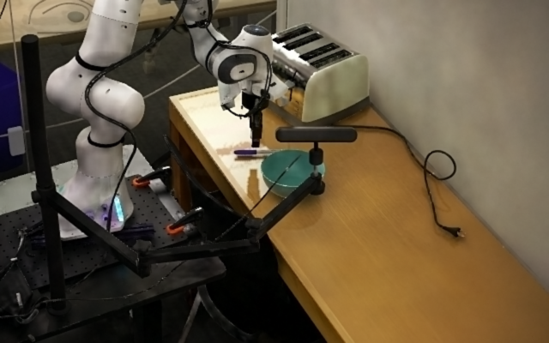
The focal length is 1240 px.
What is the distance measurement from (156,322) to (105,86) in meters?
0.80

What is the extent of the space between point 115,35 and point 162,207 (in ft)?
1.74

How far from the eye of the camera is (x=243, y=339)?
3.34m

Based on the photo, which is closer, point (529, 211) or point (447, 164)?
point (529, 211)

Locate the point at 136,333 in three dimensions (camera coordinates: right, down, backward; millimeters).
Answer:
(-380, 447, -3414)

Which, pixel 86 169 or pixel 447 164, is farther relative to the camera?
pixel 447 164

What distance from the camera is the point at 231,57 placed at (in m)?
3.16

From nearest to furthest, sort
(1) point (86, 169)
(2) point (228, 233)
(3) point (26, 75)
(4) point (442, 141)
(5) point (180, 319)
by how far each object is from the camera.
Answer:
(3) point (26, 75)
(1) point (86, 169)
(2) point (228, 233)
(4) point (442, 141)
(5) point (180, 319)

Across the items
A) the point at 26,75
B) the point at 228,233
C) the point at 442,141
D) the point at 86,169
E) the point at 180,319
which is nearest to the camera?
the point at 26,75

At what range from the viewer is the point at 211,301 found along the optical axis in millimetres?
3456

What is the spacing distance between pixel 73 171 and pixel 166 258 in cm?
88.9

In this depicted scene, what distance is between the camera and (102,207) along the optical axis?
299.7 cm

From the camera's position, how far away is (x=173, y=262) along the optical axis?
3.01 meters

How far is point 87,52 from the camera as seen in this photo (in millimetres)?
2841

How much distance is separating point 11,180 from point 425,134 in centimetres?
115.2

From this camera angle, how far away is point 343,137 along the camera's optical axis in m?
2.60

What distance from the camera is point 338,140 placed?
8.530 ft

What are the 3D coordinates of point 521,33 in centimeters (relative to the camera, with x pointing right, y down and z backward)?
(58.7, -33.0, -293.9)

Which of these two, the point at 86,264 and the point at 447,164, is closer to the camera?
the point at 86,264

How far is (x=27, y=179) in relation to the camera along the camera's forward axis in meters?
3.27

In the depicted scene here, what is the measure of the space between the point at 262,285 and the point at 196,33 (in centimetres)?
67.8

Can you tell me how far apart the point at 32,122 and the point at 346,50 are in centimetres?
129.0

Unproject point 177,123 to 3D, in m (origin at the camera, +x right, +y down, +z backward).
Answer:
(-0.287, -0.141, -3.669)
